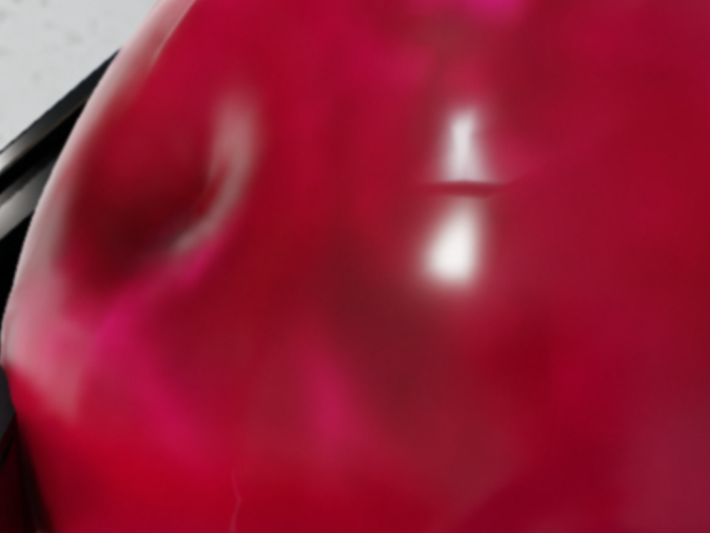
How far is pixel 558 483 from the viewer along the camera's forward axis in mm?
91

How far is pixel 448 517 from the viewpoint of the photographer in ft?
0.30

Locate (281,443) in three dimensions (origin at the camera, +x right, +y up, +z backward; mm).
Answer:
(-4, -10, -95)

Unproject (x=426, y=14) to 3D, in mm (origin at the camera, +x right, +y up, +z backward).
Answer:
(4, 14, -99)

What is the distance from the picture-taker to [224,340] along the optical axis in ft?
0.32

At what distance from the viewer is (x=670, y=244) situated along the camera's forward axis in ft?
0.30

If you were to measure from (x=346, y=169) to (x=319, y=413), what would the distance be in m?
0.01

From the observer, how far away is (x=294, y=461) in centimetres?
9.5

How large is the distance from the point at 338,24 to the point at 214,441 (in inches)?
0.97

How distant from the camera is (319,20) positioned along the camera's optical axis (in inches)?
4.02

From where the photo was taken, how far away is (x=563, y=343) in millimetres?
91

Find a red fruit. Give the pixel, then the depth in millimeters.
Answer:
(665,527), 90 millimeters

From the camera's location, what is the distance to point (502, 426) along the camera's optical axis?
9.1 centimetres
